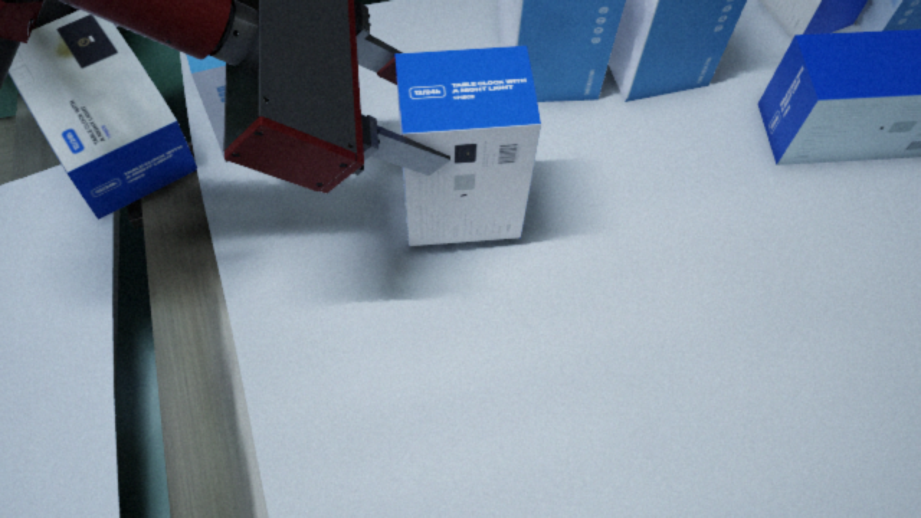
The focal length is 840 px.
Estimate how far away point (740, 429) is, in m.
0.66
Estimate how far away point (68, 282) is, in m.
0.71
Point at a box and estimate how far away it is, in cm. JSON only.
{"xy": [844, 76], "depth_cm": 70.9}
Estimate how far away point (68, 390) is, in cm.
66.6
